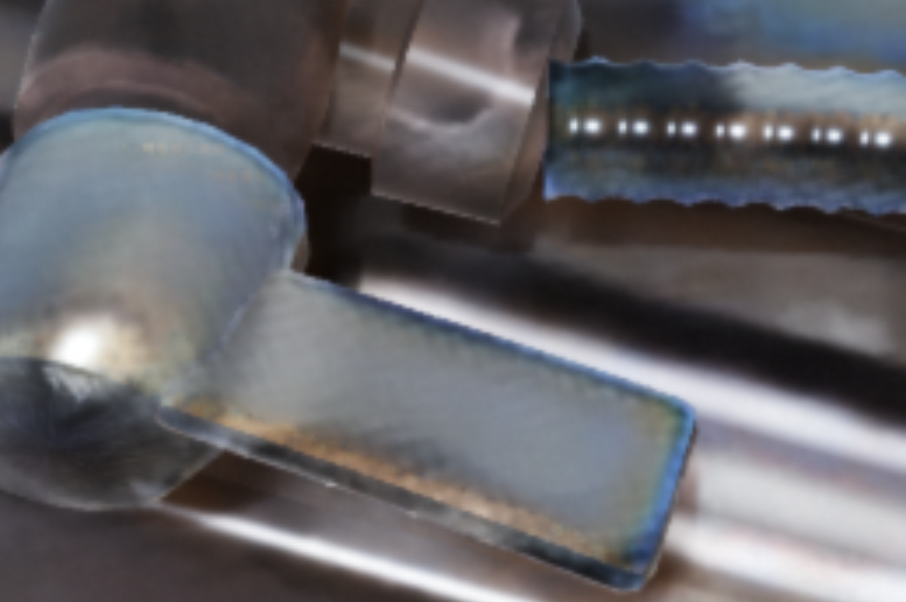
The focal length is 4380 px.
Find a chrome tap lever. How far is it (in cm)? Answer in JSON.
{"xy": [50, 358], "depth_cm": 36.5}
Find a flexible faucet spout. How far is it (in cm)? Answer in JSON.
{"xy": [862, 117], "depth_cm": 38.5}
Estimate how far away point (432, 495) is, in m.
0.36
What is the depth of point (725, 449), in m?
0.44
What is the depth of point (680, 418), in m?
0.36
